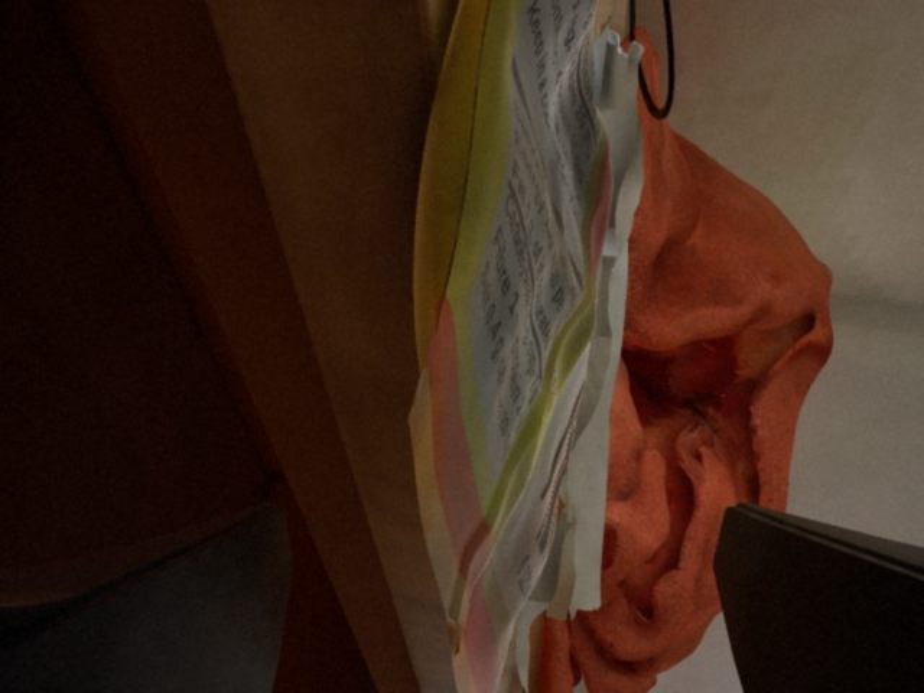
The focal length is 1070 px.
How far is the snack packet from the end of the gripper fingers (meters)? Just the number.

0.047

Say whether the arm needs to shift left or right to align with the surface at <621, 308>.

right

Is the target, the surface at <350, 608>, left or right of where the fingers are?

left

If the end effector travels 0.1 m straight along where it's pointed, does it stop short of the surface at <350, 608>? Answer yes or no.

yes

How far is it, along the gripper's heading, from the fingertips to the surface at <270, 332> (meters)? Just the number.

0.126

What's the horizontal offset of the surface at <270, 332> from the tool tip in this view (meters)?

0.054 left

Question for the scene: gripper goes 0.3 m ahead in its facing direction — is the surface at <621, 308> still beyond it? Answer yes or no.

no

